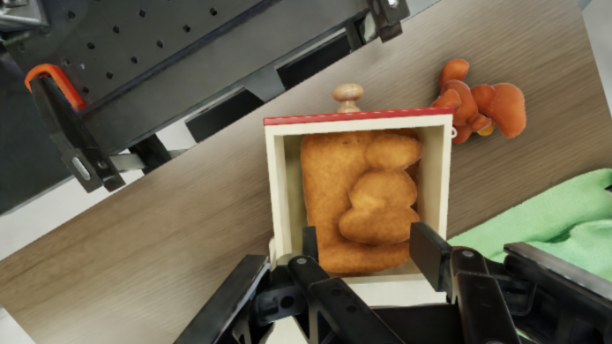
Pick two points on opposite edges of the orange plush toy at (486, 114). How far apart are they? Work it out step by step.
Physical span ≈ 7.0 cm
Edge pixels: (440, 91), (521, 132)
Apparent span = √((521 − 440)² + (132 − 91)²) = 91 px
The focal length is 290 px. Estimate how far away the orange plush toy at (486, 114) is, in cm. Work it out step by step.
Depth = focal length × physical span ÷ apparent span = 290 × 7.0 ÷ 91 = 22.3 cm
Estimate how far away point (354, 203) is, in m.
0.210
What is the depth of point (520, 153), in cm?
27.5
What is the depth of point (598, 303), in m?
0.087
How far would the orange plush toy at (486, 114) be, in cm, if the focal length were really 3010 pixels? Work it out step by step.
Depth = focal length × physical span ÷ apparent span = 3010 × 7.0 ÷ 91 = 231.5 cm
